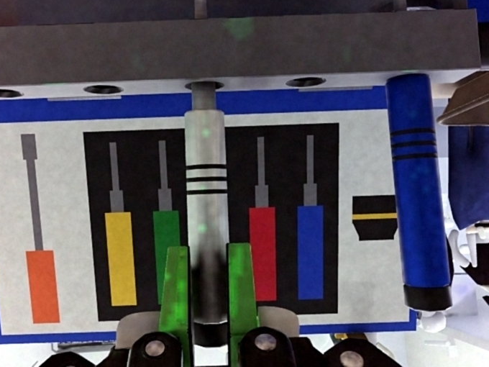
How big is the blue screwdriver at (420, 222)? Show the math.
Physical span ~ 7.5 cm
Endpoints: (406, 74), (429, 312)
Apparent span = sqrt((429 - 406)**2 + (312 - 74)**2) = 239 px
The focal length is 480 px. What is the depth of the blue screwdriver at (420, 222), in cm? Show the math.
Depth = focal length * physical span / apparent span = 480 * 7.5 / 239 = 15.1 cm
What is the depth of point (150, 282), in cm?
35.0
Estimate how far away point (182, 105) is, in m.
0.329
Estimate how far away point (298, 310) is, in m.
0.353
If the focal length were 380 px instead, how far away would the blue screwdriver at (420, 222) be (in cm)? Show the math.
Depth = focal length * physical span / apparent span = 380 * 7.5 / 239 = 11.9 cm
